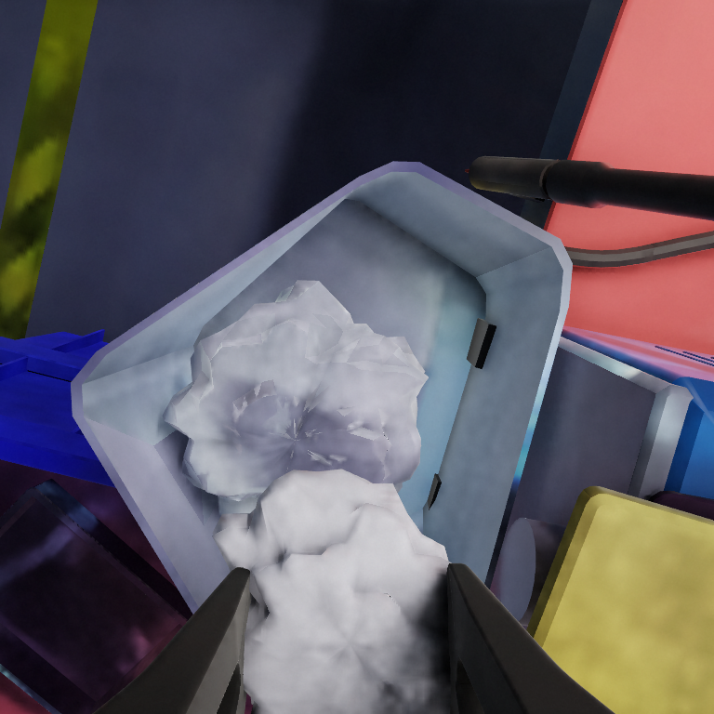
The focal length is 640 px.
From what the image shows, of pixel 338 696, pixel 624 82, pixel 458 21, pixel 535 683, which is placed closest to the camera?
pixel 535 683

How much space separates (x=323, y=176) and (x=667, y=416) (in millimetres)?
853

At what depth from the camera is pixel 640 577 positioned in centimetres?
11.6

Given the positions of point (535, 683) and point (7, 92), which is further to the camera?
point (7, 92)

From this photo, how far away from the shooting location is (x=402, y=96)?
35.63 inches

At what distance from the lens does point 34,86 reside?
89.4 centimetres

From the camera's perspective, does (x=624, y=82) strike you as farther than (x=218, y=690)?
Yes

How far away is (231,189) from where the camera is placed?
3.029ft

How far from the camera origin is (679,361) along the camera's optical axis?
0.158 meters

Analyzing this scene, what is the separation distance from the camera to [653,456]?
12.3cm

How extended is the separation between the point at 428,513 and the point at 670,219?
131 mm

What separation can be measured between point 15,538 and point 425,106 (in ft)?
2.428

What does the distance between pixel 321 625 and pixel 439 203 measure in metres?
0.130

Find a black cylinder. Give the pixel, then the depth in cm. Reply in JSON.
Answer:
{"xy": [507, 178], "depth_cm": 21.0}

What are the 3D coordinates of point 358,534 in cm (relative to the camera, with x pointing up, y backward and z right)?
(-2.9, -10.6, 0.0)

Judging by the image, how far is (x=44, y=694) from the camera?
0.574 metres

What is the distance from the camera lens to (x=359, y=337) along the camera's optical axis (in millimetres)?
180

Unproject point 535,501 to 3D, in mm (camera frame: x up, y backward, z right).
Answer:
(-39, -174, 49)

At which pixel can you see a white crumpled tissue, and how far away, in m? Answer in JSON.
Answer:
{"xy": [337, 628], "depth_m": 0.100}

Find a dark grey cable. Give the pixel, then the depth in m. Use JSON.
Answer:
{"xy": [696, 244], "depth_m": 0.208}
